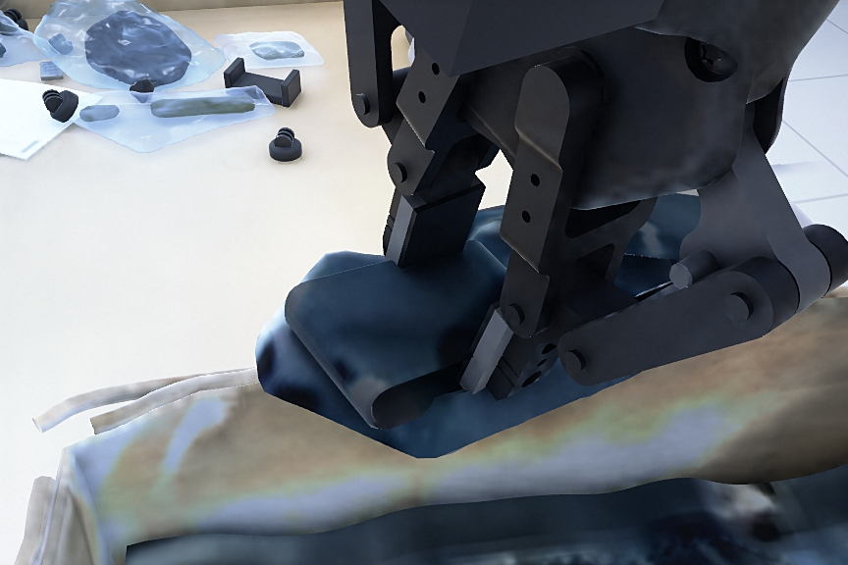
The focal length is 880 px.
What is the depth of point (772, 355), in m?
0.35
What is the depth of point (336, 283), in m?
0.22
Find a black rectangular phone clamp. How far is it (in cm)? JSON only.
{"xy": [292, 85], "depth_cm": 79.7}
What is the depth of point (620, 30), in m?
0.14
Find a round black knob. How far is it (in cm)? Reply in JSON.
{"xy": [54, 100], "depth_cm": 72.8}
